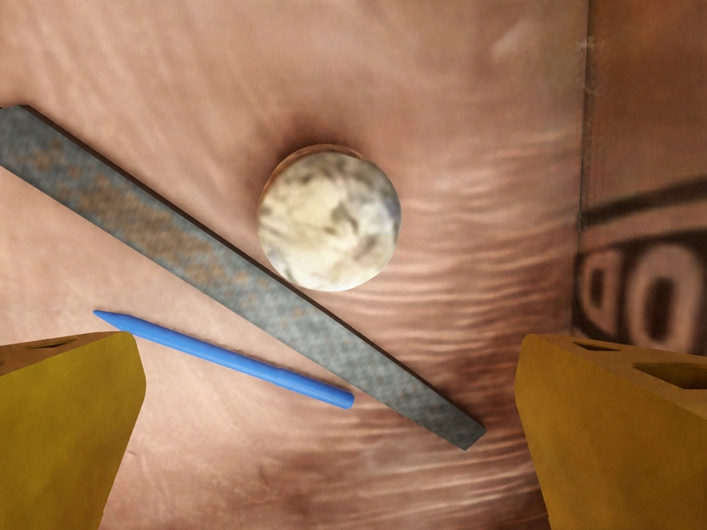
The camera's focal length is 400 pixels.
Query: What distance separates the grey metal file at x=94, y=197 from the camera? A rough figure will do.
Result: 6 in
Query: From the camera, how far is the small short cylinder at x=316, y=226? A rough figure will do.
Result: 6 in
Query: Work out which of the blue pen at x=183, y=339 and pixel x=136, y=7 is closer to the camera.
Result: Pixel x=136, y=7
